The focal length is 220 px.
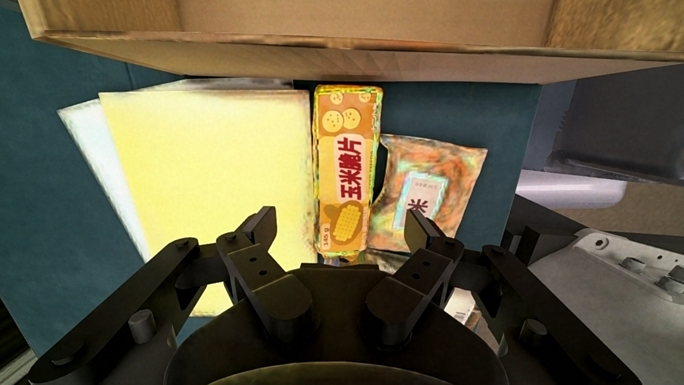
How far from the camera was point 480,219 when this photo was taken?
0.911 feet

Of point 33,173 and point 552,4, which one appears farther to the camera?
point 33,173

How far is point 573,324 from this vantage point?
6.3cm

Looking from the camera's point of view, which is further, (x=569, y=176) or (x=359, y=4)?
(x=569, y=176)

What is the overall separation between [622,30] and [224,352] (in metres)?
0.280

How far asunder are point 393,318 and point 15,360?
1065mm

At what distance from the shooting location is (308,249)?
285 millimetres

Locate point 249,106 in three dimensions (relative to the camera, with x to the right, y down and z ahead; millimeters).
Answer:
(-95, -88, 230)

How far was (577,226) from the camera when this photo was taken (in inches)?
12.91

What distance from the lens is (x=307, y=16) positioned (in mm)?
207

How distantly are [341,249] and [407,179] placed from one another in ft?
0.338

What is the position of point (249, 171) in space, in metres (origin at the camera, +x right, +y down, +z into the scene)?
(-0.104, -0.024, 0.253)

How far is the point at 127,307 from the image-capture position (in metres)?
0.065

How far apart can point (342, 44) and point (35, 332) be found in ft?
2.000

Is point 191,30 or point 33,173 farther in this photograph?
point 33,173

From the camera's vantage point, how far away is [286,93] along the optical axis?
0.226 meters

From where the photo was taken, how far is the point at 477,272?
0.097 m

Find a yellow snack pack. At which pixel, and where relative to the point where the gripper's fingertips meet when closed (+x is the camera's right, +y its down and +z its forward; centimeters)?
[340, 167], offset (0.0, -4.0, 5.5)
